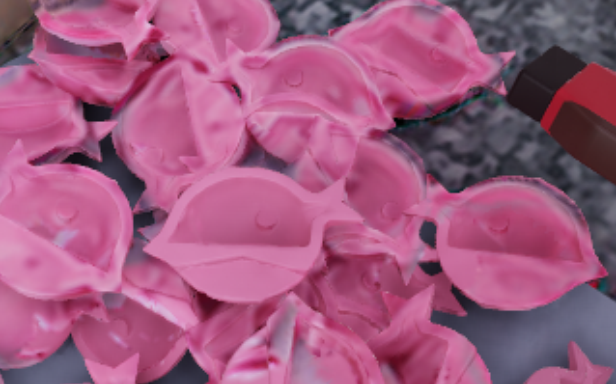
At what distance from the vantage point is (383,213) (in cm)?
27.9

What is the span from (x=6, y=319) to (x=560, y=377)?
4.56 inches

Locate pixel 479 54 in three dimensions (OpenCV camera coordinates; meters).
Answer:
(0.040, -0.032, 0.292)

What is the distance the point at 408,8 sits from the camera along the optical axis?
0.300 metres

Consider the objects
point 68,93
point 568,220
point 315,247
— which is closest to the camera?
point 315,247

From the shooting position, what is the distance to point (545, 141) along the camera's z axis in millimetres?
297

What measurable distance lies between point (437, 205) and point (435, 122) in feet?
0.114

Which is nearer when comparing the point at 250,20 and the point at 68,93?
the point at 68,93

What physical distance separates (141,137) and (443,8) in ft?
0.258

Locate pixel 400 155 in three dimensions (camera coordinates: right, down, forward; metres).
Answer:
(0.021, -0.008, 0.279)

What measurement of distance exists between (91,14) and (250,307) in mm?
89

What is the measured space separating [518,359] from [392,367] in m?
0.031

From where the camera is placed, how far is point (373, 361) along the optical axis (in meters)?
0.231

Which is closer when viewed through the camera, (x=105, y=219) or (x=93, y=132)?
(x=105, y=219)

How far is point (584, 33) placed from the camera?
31.4 cm

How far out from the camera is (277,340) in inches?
9.21

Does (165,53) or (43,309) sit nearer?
(43,309)

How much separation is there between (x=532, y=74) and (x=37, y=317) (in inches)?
4.65

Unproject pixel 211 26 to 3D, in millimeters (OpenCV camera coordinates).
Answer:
(-25, -42, 312)

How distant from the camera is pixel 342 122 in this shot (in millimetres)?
283

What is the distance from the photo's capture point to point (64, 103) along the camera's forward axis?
11.31 inches

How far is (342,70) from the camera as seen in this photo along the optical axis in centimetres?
29.3

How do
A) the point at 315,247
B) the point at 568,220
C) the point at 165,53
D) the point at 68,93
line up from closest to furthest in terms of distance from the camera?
the point at 315,247 → the point at 568,220 → the point at 68,93 → the point at 165,53
